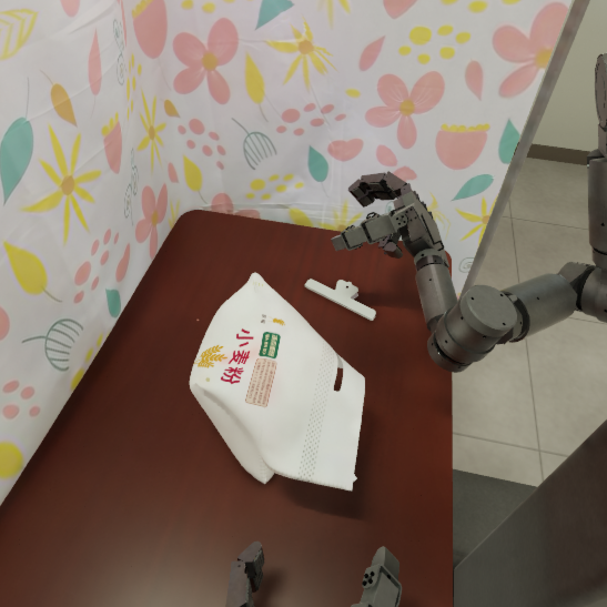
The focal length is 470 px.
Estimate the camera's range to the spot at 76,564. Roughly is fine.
roughly 61 cm
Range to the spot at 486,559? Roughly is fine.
roughly 72 cm
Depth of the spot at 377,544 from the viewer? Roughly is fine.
roughly 63 cm
